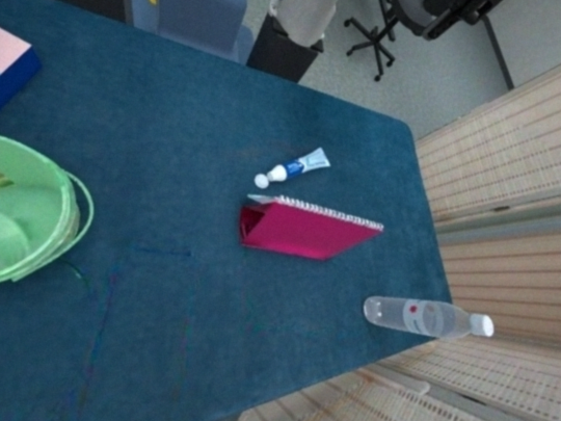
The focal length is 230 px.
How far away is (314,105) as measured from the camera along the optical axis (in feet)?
2.084

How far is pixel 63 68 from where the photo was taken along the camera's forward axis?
1.220 ft

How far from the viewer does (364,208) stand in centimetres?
62.4

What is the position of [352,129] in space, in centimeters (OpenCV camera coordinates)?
(21.5, -23.8, 68.8)

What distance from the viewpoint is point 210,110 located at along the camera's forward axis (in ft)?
1.572

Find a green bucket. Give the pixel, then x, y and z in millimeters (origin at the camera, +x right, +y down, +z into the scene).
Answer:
(22,219), at (-347, 13, 298)

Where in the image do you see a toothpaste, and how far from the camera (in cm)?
(311,161), 54.9 cm

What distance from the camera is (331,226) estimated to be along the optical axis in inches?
14.72

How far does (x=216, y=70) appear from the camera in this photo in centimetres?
51.3

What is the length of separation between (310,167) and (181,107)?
300 mm

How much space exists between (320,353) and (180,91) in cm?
59.7

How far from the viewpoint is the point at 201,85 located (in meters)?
0.484

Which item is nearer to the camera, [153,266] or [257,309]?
[153,266]

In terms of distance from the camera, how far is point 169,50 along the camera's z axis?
47.1cm

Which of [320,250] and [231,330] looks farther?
[320,250]

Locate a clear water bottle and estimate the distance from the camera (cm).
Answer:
(407, 312), 44.0 cm

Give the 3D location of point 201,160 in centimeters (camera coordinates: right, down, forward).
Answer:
(-15.3, -9.5, 44.1)

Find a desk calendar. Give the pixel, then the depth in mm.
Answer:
[289, 218], 349 mm

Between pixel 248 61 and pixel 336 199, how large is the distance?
2.064 ft

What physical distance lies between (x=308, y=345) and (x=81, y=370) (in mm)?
359
